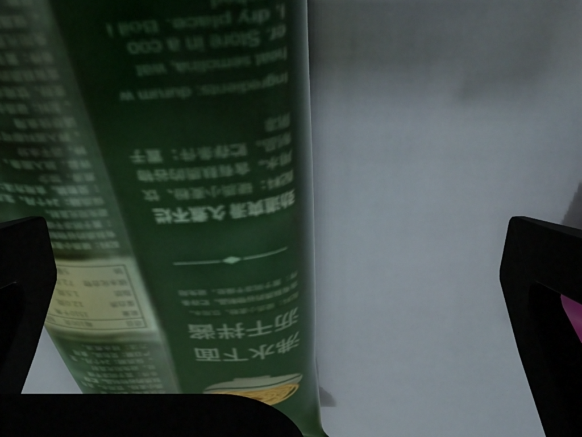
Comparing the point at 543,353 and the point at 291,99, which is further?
the point at 291,99

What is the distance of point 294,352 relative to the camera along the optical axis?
0.195 meters

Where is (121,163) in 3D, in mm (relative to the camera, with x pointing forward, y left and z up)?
(135, 37, 12)

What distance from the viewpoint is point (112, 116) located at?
12.7cm

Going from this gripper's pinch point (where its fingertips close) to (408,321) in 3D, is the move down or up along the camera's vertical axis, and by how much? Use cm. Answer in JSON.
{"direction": "down", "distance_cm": 3.2}

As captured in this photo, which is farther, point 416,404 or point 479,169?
point 416,404

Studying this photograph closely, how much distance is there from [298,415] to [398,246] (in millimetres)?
76

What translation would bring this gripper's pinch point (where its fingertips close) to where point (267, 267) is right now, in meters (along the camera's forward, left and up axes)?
(0.040, 0.004, -0.007)

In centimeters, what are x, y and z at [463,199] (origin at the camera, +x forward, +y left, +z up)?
(18.0, -5.0, 0.6)

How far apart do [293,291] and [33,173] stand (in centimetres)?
7.5

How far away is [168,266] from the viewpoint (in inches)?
6.29

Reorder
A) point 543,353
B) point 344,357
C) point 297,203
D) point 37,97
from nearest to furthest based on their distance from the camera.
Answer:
point 543,353, point 37,97, point 297,203, point 344,357

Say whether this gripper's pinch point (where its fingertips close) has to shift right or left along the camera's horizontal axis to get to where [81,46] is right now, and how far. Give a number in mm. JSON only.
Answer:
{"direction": "left", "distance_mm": 37}

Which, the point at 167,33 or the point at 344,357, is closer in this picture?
the point at 167,33

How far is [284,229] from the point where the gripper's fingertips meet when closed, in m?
0.033

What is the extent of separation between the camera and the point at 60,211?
0.483 ft

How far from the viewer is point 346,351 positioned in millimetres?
236

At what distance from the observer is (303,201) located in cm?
15.5

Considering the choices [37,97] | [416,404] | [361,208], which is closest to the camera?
[37,97]

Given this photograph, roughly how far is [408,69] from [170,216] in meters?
0.067

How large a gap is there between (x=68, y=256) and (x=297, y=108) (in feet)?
0.238

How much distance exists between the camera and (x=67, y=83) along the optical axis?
122mm

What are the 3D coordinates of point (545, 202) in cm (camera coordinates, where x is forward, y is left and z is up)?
(18.2, -7.5, 0.5)

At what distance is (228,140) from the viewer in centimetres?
13.1

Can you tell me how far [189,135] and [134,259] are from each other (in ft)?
0.147

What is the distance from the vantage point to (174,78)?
11.9 cm
